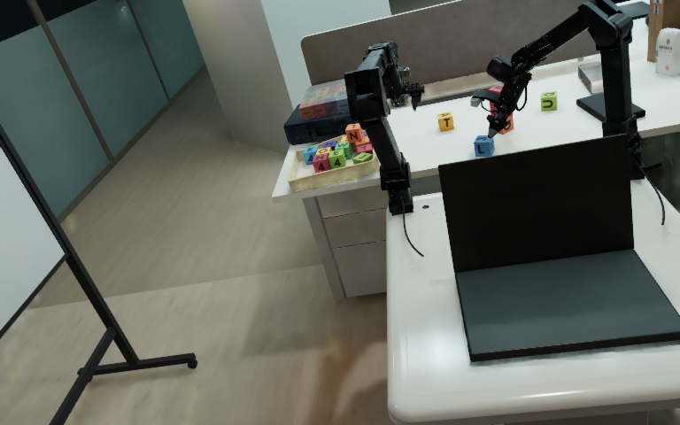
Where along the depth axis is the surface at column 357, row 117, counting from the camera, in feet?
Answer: around 4.3 ft
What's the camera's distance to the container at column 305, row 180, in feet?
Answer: around 6.0 ft
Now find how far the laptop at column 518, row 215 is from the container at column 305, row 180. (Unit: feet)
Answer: around 2.7 ft
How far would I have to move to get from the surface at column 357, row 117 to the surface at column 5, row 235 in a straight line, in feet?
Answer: around 4.1 ft
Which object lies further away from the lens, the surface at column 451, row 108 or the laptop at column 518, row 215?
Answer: the surface at column 451, row 108
